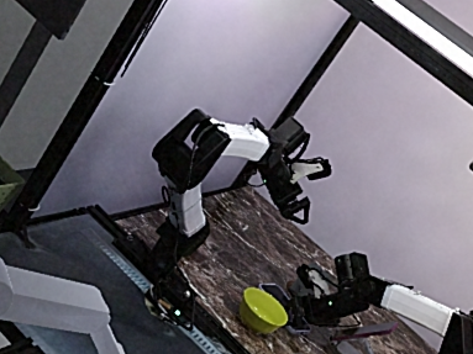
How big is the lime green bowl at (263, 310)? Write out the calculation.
True size ≈ 11.1 cm
Opposite edges: (243, 294), (277, 329)
Size in pixels = √((277 − 243)² + (329 − 294)²) = 49 px
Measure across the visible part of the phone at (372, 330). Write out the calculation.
True size ≈ 15.5 cm
Opposite edges: (331, 336), (396, 327)
Size in pixels = √((396 − 331)² + (336 − 327)²) = 66 px
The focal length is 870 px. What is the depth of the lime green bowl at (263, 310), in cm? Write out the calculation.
Distance = focal length × true size / size in pixels = 870 × 11.1 / 49 = 197.1 cm
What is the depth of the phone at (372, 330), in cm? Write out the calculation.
Distance = focal length × true size / size in pixels = 870 × 15.5 / 66 = 204.3 cm
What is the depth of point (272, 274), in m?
2.162
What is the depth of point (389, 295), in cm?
179.6
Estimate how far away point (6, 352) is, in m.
1.375
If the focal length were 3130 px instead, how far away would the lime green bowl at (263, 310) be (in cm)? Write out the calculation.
Distance = focal length × true size / size in pixels = 3130 × 11.1 / 49 = 709.0 cm
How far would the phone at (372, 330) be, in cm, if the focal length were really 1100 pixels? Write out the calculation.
Distance = focal length × true size / size in pixels = 1100 × 15.5 / 66 = 258.3 cm
